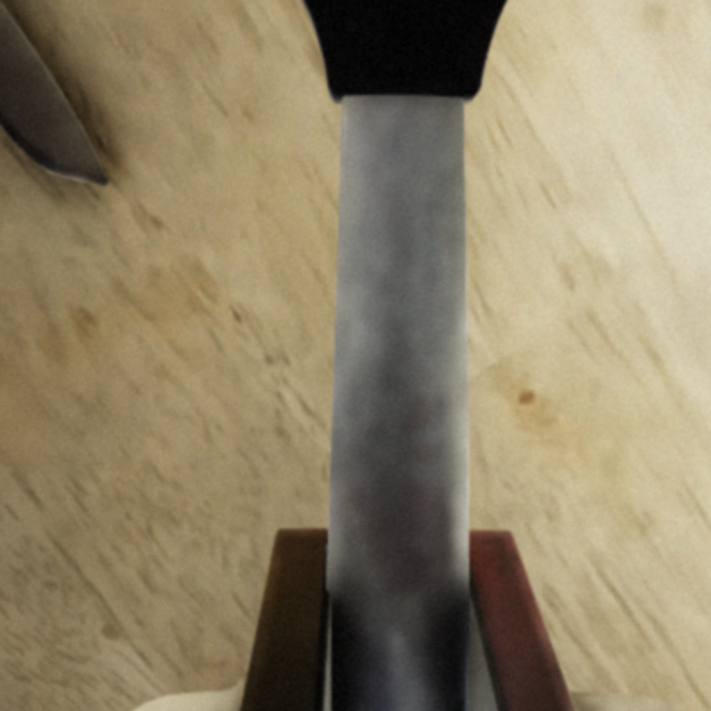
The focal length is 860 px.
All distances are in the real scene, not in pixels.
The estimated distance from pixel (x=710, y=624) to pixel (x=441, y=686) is 12.5 cm.
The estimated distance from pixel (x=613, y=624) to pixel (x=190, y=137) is 13.7 cm.
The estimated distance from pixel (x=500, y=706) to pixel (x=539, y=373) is 10.9 cm.
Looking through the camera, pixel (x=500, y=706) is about 7.4 cm away.
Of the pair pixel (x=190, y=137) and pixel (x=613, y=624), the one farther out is pixel (x=613, y=624).
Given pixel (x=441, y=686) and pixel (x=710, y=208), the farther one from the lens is pixel (x=710, y=208).
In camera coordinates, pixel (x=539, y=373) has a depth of 17.6 cm.
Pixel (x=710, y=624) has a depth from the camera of 19.2 cm.
